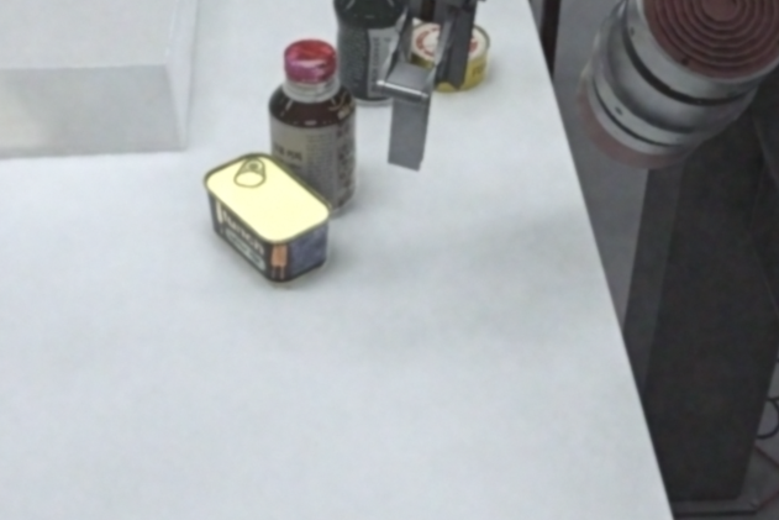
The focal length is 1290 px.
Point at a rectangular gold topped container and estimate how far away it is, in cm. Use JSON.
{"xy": [259, 229], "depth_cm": 90.6}
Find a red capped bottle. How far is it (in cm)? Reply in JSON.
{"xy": [322, 129], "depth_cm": 93.6}
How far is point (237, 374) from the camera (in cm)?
86.0
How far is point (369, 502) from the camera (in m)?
0.782
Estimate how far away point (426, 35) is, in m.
1.153
